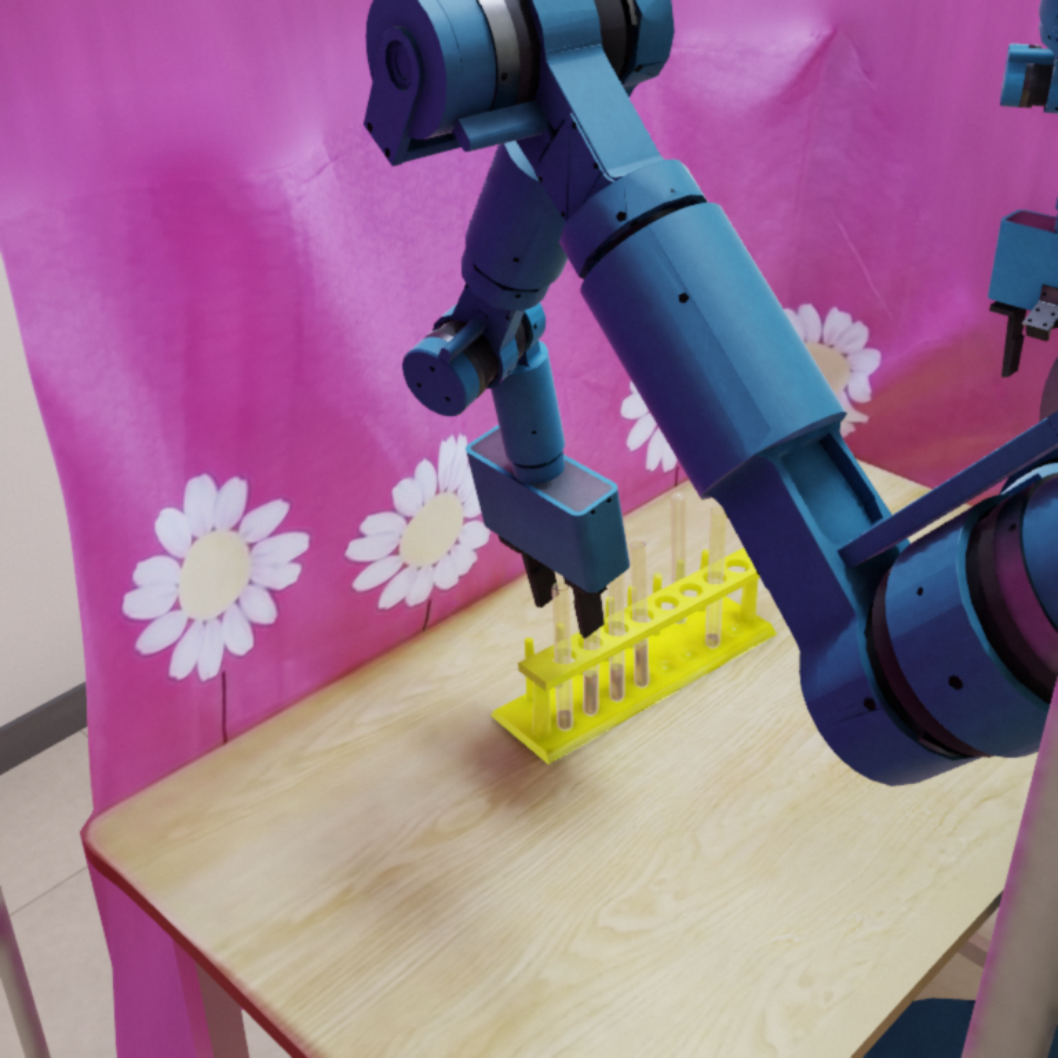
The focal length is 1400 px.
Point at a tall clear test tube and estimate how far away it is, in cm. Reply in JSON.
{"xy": [712, 576], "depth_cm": 134.3}
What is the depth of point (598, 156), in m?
0.683
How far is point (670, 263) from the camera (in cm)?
66.1
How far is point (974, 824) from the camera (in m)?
1.186
